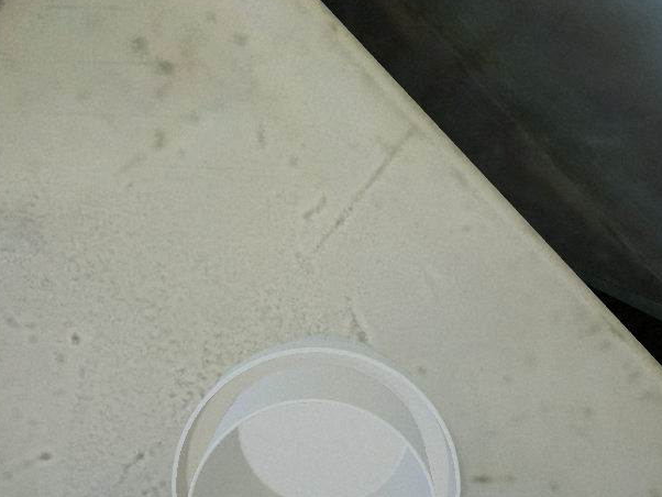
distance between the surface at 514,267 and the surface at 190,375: 10.8 cm
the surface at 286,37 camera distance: 21.2 cm
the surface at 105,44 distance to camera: 21.4 cm
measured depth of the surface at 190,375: 22.5 cm
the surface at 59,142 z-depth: 21.8 cm
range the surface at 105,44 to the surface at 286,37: 5.5 cm
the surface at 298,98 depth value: 21.4 cm
